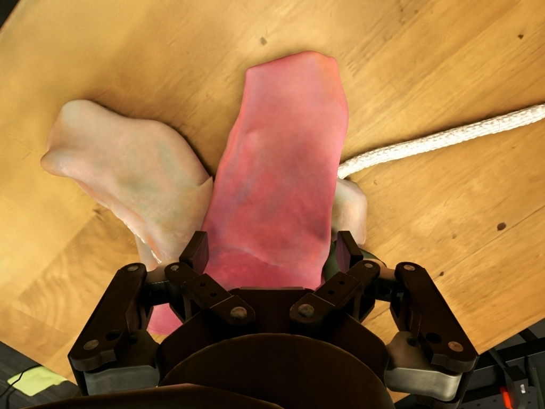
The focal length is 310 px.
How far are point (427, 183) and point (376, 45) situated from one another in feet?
0.455

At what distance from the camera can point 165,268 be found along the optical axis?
6.19 inches

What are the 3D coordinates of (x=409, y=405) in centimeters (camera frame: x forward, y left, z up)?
(51.0, -22.8, -33.4)

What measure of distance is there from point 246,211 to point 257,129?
0.058m

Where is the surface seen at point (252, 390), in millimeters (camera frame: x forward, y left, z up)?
(66, 4, -40)

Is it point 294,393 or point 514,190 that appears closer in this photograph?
point 294,393

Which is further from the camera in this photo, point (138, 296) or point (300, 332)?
point (138, 296)

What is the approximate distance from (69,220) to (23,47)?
0.155 meters

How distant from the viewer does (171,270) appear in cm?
15.5

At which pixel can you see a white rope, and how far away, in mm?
(370, 160), 273 mm

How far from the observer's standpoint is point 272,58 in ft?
0.841

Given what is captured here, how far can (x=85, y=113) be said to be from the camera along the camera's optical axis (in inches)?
9.71

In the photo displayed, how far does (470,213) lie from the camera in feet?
1.034

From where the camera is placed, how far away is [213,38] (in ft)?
0.819

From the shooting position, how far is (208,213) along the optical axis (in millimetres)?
230

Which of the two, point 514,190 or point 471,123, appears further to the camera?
point 514,190

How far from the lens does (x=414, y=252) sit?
13.06 inches

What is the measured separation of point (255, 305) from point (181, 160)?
14.9 cm
